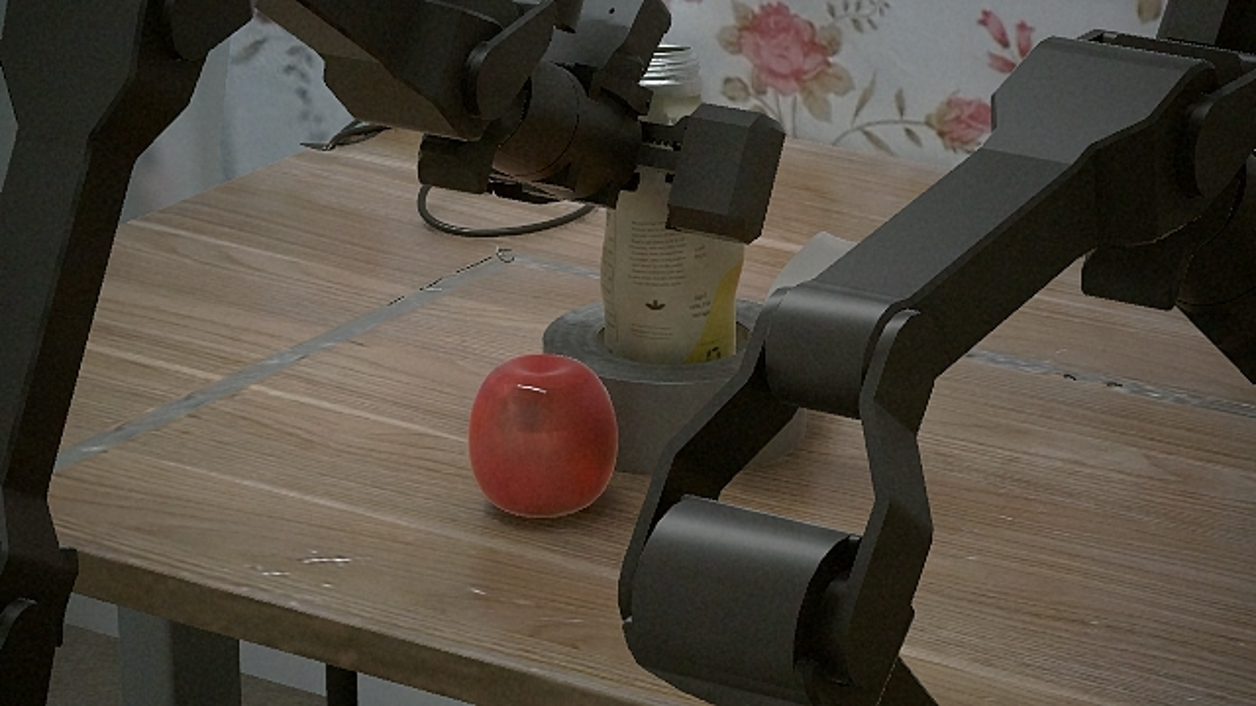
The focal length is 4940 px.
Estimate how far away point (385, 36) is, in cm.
218.5
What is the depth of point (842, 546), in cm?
151.4
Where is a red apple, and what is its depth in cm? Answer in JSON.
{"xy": [536, 438], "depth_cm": 235.8}
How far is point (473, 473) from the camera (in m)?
2.39
